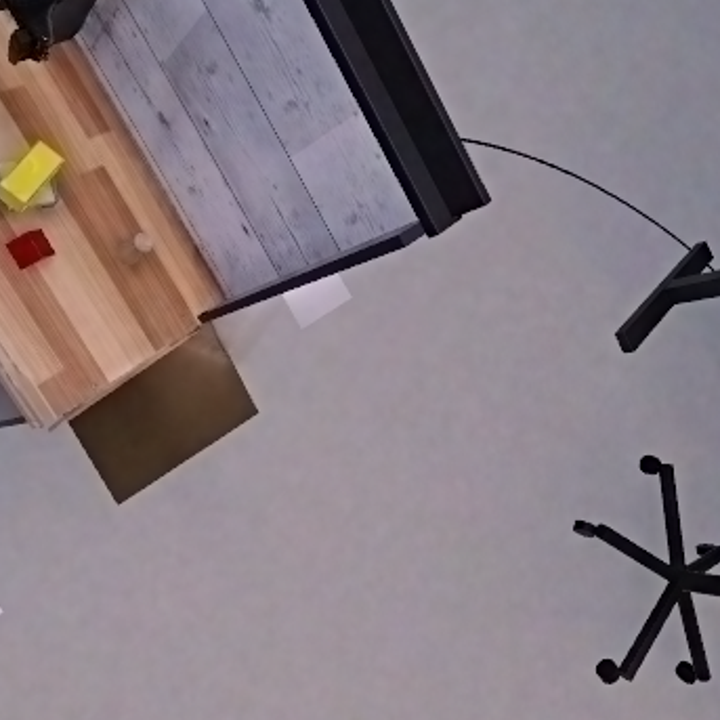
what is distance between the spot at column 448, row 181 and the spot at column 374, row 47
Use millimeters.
Just about 104 mm.
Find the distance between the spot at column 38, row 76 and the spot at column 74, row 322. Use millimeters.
It comes to 260 mm.
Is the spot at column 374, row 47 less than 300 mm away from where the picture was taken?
no
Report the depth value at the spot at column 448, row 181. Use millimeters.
That's 486 mm.
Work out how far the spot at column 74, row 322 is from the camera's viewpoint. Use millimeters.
I'd say 686 mm.
